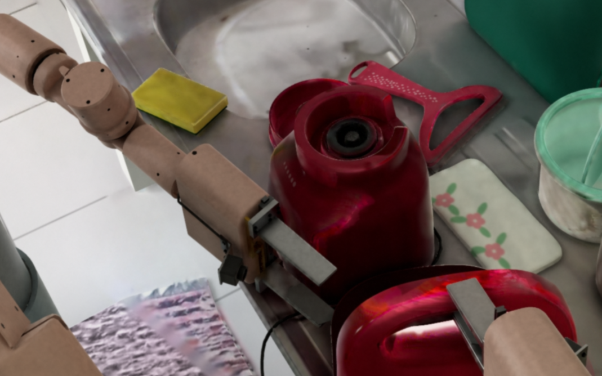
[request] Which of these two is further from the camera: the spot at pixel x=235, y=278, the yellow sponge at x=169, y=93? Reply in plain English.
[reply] The yellow sponge at x=169, y=93.
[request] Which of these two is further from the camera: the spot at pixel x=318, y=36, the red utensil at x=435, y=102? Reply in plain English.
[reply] The spot at pixel x=318, y=36.
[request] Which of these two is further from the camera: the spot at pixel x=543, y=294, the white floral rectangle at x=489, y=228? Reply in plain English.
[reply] The white floral rectangle at x=489, y=228.
